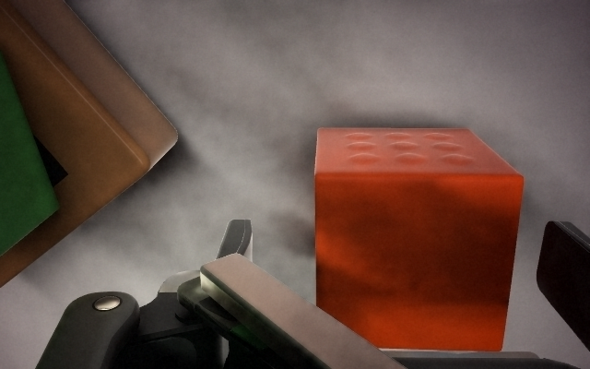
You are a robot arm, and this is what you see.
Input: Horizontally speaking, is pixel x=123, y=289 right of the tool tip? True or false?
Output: false
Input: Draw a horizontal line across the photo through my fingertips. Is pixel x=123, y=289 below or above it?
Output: below
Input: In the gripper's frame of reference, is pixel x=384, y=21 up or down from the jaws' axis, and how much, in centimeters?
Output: up: 6
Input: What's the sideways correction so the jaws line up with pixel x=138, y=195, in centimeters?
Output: left: 9
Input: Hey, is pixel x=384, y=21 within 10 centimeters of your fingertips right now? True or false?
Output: true
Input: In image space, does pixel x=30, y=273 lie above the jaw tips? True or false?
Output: false
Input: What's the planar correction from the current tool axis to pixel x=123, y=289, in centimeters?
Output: left: 10 and down: 4
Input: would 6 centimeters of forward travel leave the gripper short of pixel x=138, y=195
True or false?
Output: false
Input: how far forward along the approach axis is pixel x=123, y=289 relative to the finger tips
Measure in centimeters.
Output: 3
